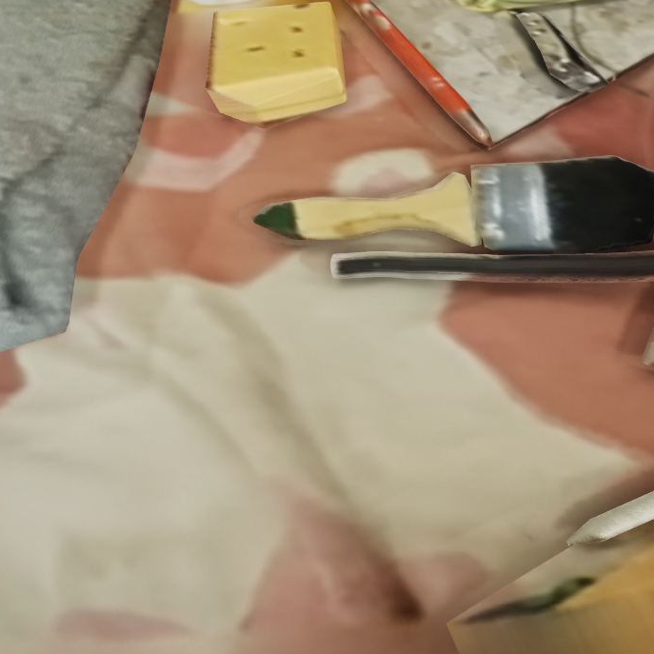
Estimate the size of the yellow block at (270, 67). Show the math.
Actual size: about 8.1 cm
Edge pixels: (206, 73), (342, 61)
Apparent size = sqrt((342 - 206)^2 + (73 - 61)^2) = 137 px
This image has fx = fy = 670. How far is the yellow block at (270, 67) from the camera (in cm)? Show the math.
Depth = focal length * actual size / apparent size = 670 * 8.1 / 137 = 39.6 cm
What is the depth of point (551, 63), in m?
0.33
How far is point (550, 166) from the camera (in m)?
0.30
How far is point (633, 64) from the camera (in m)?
0.33
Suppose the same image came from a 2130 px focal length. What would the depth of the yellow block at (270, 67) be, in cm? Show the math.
Depth = focal length * actual size / apparent size = 2130 * 8.1 / 137 = 125.9 cm
